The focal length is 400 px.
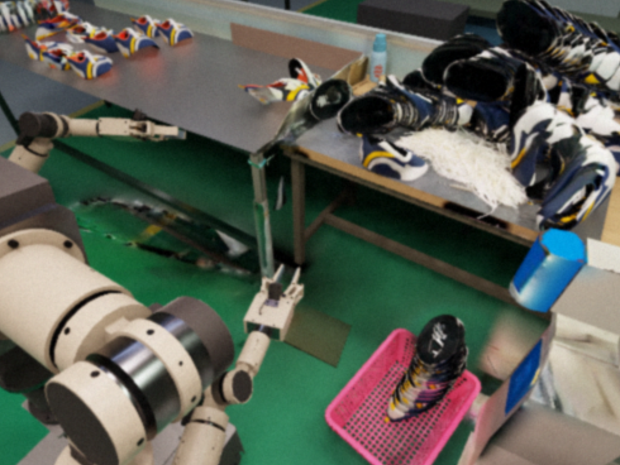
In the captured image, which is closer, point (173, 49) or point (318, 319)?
point (318, 319)

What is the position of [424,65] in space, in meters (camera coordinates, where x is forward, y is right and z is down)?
(1.606, 0.452, -0.660)

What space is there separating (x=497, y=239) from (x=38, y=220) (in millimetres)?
2264

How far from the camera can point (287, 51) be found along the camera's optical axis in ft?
6.903

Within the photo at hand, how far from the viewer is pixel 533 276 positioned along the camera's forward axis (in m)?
0.899

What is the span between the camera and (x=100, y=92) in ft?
6.027

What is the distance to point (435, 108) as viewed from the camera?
4.924ft

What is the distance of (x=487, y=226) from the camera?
4.234 ft

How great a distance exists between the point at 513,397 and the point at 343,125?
108.6 centimetres

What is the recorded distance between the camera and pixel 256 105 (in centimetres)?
174.9

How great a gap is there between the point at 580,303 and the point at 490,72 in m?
0.920

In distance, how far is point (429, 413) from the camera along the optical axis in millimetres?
1550

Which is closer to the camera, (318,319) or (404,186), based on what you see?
(404,186)

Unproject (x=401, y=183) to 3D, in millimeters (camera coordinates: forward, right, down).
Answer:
(1354, 310, -163)

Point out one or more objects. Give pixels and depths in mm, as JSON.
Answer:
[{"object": "pink plastic basket", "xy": [466, 397], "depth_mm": 1493}]

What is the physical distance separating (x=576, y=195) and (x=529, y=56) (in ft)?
1.818

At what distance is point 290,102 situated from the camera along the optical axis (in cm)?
176.6

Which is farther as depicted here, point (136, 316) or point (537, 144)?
point (537, 144)
